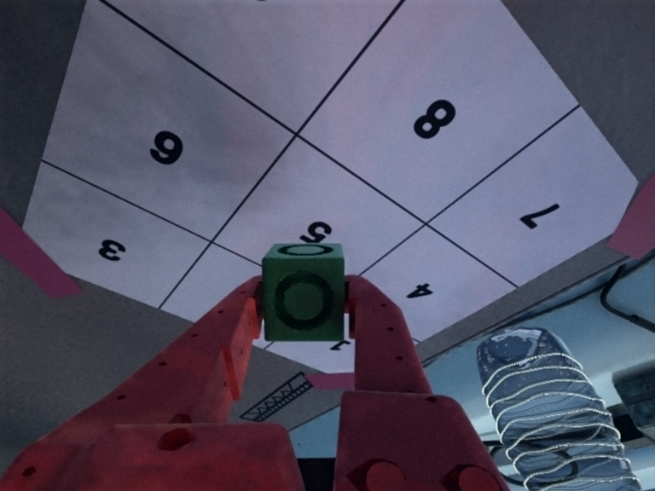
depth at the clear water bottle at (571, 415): 208 mm.
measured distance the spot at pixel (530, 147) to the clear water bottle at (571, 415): 170 mm.
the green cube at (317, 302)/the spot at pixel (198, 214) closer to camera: The green cube at (317, 302).
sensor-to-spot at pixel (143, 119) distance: 112 mm.
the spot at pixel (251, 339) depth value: 102 mm.
